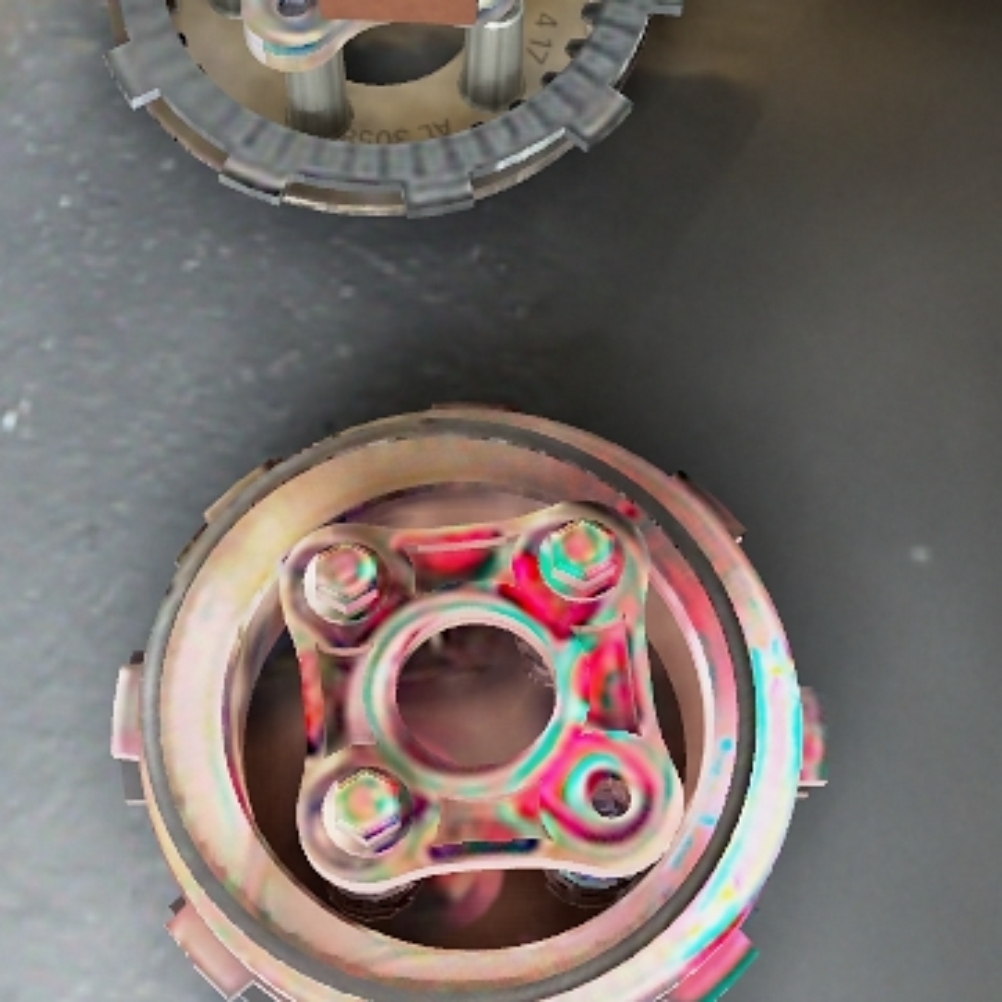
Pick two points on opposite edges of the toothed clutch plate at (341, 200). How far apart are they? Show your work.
True size ≈ 2.3 cm
Edge pixels: (288, 193), (404, 203)
Apparent size = sqrt((404 - 288)^2 + (203 - 193)^2) = 116 px
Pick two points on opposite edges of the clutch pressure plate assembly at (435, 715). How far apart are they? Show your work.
True size ≈ 9.2 cm
Edge pixels: (160, 715), (735, 715)
Apparent size = 735 - 160 = 575 px
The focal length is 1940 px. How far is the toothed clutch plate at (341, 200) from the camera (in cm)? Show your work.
Distance from the camera = focal length * true size / apparent size = 1940 * 2.3 / 116 = 38.5 cm
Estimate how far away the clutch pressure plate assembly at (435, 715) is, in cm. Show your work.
Distance from the camera = focal length * true size / apparent size = 1940 * 9.2 / 575 = 31.0 cm
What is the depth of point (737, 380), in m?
0.369
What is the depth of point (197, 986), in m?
0.329
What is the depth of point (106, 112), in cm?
40.3
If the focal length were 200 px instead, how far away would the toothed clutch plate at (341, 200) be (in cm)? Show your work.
Distance from the camera = focal length * true size / apparent size = 200 * 2.3 / 116 = 4.0 cm
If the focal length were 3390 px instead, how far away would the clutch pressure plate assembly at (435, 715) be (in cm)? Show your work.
Distance from the camera = focal length * true size / apparent size = 3390 * 9.2 / 575 = 54.2 cm
